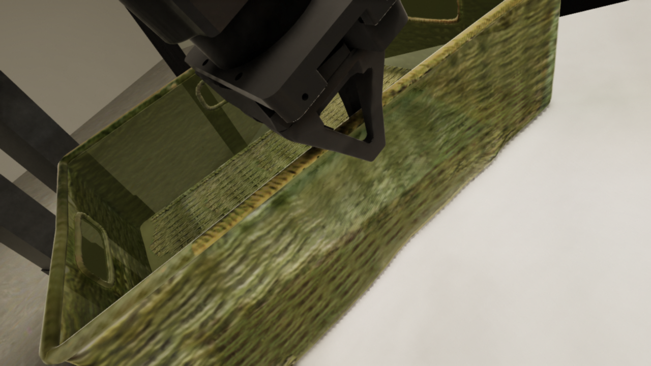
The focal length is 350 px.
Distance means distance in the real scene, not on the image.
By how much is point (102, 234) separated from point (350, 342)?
23.2 centimetres

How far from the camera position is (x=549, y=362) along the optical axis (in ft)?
0.604

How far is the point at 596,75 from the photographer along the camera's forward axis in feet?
1.050

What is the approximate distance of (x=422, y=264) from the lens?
0.834ft

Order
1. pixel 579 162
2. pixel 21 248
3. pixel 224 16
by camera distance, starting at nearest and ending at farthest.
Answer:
pixel 224 16 → pixel 579 162 → pixel 21 248

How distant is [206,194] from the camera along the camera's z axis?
0.420 meters

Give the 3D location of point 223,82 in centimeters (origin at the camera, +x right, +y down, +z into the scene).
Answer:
(-4.3, -4.2, 14.8)

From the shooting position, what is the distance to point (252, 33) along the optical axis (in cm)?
12.7

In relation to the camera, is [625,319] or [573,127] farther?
[573,127]

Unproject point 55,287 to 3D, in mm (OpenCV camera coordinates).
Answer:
(-150, 58, 197)

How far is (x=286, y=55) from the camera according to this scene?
12.1 centimetres

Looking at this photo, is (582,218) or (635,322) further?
(582,218)

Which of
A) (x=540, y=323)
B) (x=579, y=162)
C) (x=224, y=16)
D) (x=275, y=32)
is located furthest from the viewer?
(x=579, y=162)

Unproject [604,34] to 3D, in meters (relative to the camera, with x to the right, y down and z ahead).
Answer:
(0.281, -0.149, 0.357)

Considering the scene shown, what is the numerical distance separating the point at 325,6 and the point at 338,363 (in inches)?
8.11

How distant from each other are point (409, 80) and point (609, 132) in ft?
0.589

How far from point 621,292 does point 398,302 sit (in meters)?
0.123

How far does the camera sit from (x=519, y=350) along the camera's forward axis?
0.634 ft

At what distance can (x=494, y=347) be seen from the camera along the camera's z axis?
0.653 ft

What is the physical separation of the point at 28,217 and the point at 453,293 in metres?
0.509

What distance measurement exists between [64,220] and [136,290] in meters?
0.138

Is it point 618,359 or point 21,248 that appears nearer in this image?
point 618,359

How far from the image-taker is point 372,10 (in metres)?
0.120
